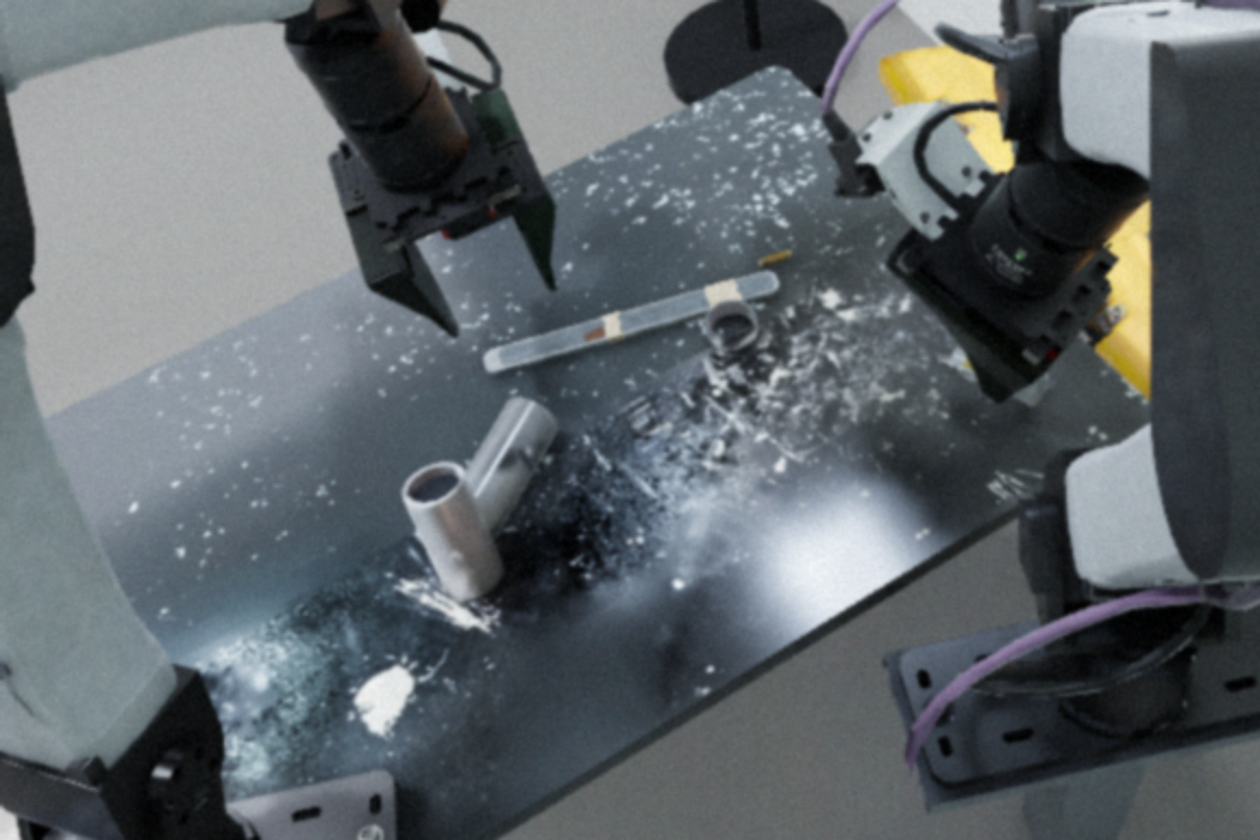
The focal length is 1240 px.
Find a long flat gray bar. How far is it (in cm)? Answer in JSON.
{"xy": [508, 362], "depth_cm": 80.5}
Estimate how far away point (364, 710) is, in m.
0.669
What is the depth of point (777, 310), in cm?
81.0
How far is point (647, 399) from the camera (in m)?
0.773
